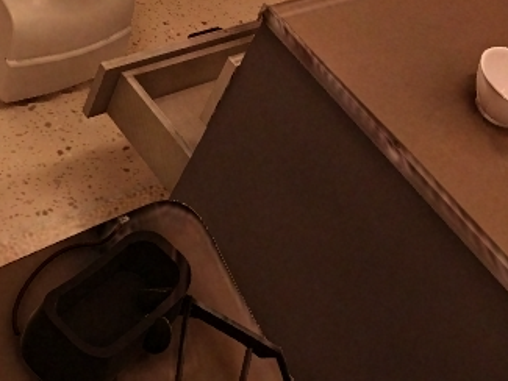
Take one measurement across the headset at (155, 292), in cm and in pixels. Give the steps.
Real size ~ 12.5 cm
Edge pixels: (155, 233), (155, 354)
Size in the image = 354 - 233 = 121 px
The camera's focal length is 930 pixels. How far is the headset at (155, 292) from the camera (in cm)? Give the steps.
Distance from the camera = focal length * real size / size in the image = 930 * 12.5 / 121 = 96.1 cm
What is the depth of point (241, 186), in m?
1.486
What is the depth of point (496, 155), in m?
1.285
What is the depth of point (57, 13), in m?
2.077
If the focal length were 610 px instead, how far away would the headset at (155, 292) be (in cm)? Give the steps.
Distance from the camera = focal length * real size / size in the image = 610 * 12.5 / 121 = 63.0 cm
